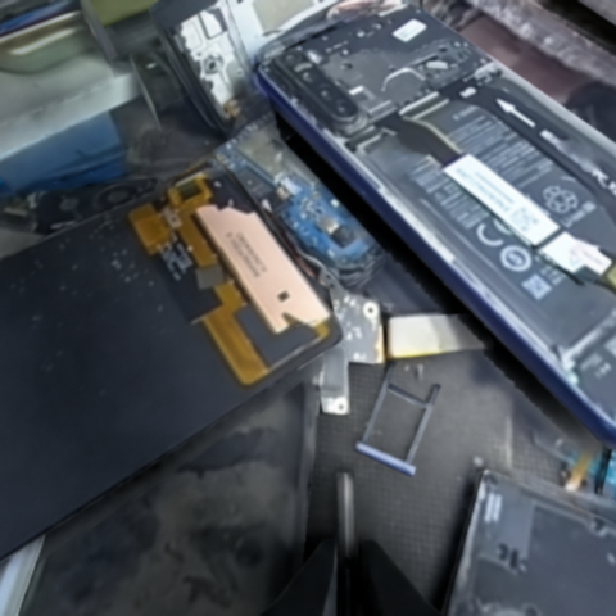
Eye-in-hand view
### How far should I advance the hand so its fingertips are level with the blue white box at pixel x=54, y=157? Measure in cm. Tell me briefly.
5.4cm in the pointing direction.

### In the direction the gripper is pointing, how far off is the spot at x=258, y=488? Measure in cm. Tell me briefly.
0.5cm or so.

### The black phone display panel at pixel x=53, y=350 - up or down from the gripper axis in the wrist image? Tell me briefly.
Up, in its own frame.

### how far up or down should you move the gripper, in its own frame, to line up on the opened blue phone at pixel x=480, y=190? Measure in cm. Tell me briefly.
Should be 8.8cm up.

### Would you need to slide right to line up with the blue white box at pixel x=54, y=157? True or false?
False

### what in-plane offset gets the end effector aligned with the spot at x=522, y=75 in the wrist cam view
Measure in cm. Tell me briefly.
6.6cm to the right and 13.9cm up.

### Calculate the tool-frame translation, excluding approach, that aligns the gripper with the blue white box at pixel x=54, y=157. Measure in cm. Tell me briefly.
Shift 9.9cm to the left and 10.4cm up.

